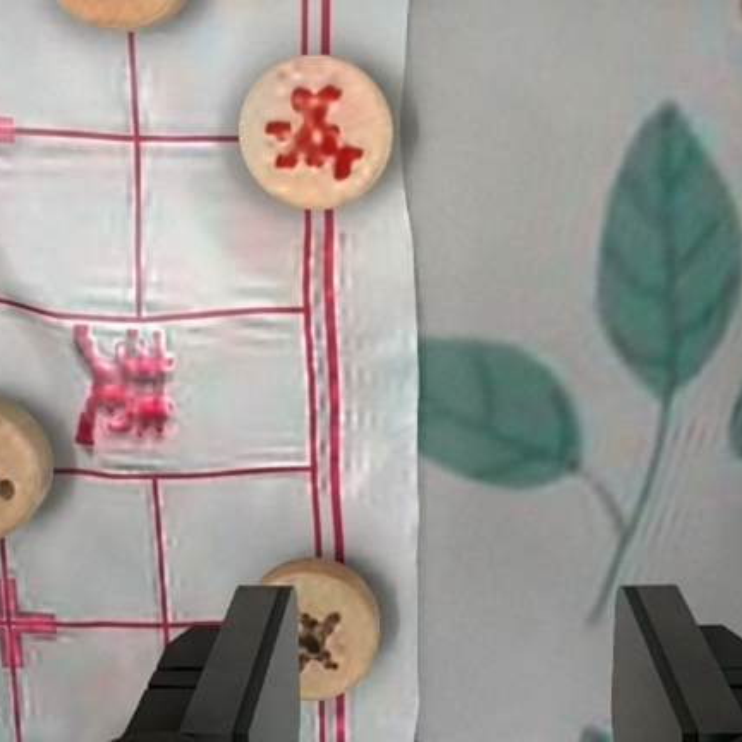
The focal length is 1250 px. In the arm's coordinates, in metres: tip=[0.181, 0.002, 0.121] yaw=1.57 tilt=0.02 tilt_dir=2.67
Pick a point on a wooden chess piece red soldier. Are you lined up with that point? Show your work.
Wooden chess piece red soldier: at (320, 127)
Going straight down, the gripper lands at: (442, 475)
Error right in the picture ≈ -0.020 m
Error up in the picture ≈ 0.063 m
Picture right, in the arm's axes = (cos(yaw), sin(yaw)) = (cos(1.57), sin(1.57)) = (0.001, 1.000)
Picture up, in the arm's axes = (-sin(yaw), cos(yaw)) = (-1.000, 0.001)
Move = error right × picture right + error up × picture up = -0.020 × (0.001, 1.000) + 0.063 × (-1.000, 0.001) = (-0.063, -0.020) m
Goal = tip + move = (0.181, 0.002) + (-0.063, -0.020) = (0.118, -0.018) m
Length of the move = √((-0.063)² + (-0.020)²) = 0.066 m
Lined up (within 0.02 m)? 0.066 ≥ 0.02, so no
